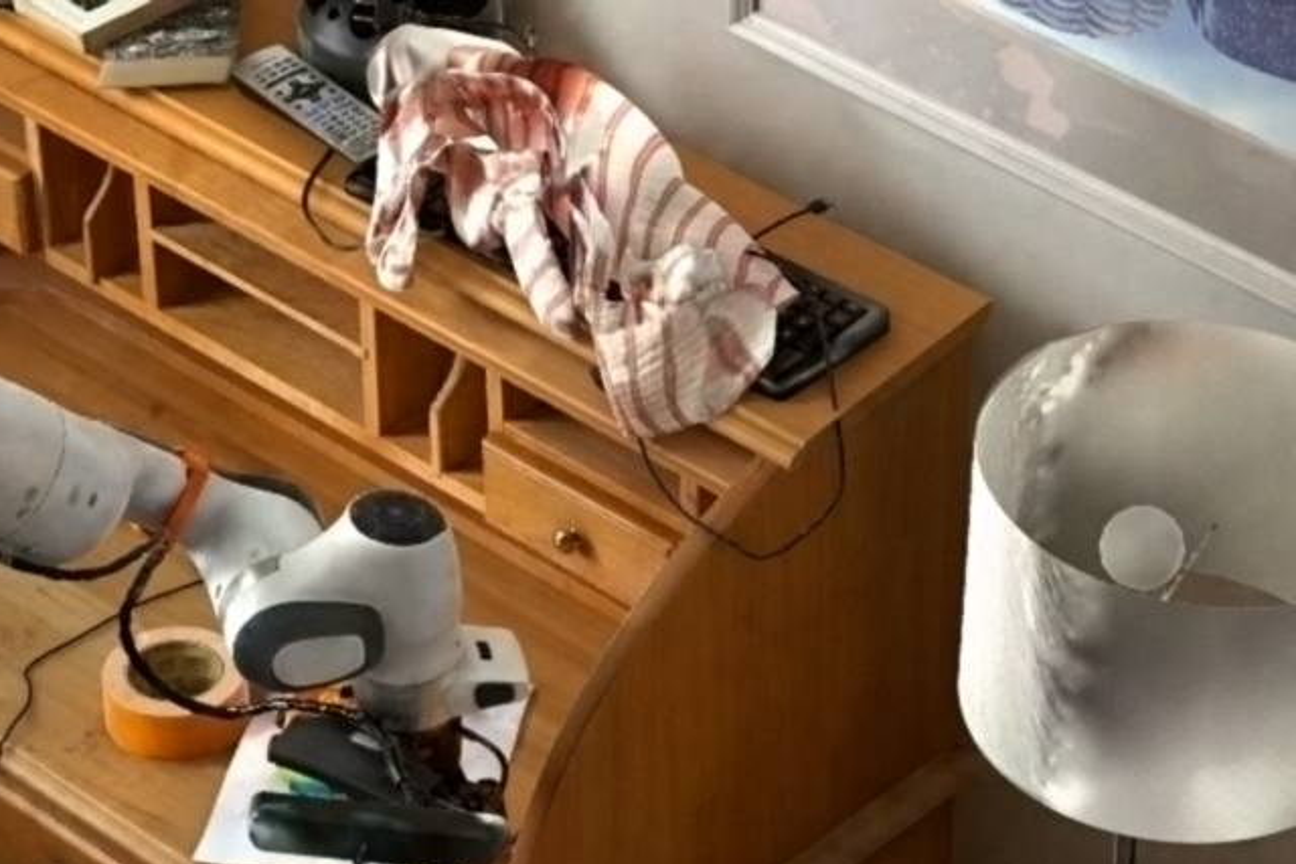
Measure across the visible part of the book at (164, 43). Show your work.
Physical size: about 11.0 cm
Edge pixels: (103, 47), (238, 40)
Size in the image = sqrt((238 - 103)^2 + (47 - 40)^2) = 135 px
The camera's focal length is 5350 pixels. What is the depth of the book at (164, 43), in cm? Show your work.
Depth = focal length * physical size / size in the image = 5350 * 11.0 / 135 = 435.9 cm
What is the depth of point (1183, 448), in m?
3.920
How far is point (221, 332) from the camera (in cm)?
451.8
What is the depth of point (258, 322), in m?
4.530
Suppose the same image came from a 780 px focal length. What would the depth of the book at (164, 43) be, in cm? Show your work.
Depth = focal length * physical size / size in the image = 780 * 11.0 / 135 = 63.6 cm
